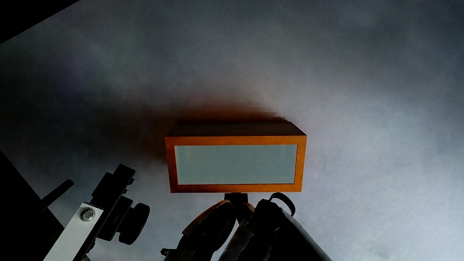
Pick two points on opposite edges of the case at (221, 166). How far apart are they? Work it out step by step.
Real span ≈ 13.1 cm
Endpoints: (168, 167), (303, 166)
Span in the image = sqrt((303 - 168)^2 + (167 - 166)^2) = 135 px
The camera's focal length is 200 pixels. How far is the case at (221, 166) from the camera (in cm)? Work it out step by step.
Depth = focal length * real span / span in the image = 200 * 13.1 / 135 = 19.4 cm
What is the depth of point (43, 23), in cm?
20.6
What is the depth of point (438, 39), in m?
0.211
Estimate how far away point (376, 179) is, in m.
0.257
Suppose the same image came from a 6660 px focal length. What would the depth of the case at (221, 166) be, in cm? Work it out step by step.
Depth = focal length * real span / span in the image = 6660 * 13.1 / 135 = 646.3 cm
